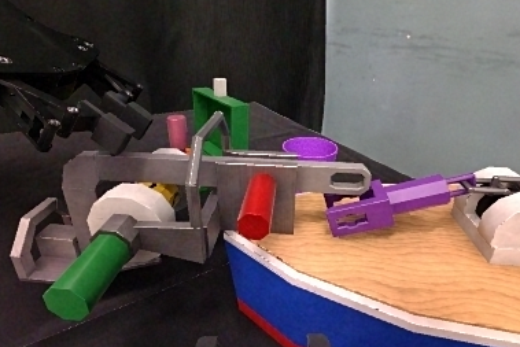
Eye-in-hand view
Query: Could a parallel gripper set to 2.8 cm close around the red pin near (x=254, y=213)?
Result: yes
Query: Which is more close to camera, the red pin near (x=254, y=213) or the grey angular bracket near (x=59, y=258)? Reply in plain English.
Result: The red pin is in front.
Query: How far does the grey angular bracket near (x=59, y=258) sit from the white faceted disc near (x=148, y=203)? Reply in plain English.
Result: Estimated: 12.5 cm.
